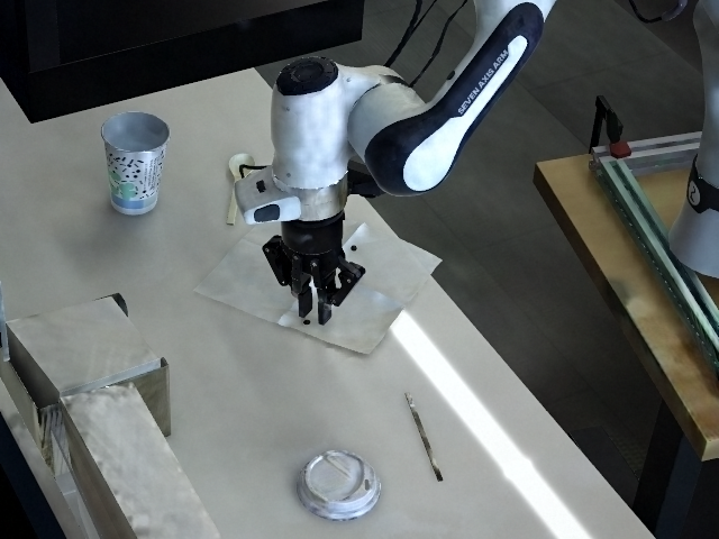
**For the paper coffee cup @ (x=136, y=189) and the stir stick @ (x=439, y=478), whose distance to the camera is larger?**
the paper coffee cup

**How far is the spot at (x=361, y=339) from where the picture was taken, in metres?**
approx. 1.99 m

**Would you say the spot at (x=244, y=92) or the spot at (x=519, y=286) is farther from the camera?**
the spot at (x=519, y=286)

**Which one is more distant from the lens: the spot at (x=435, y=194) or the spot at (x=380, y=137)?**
the spot at (x=435, y=194)

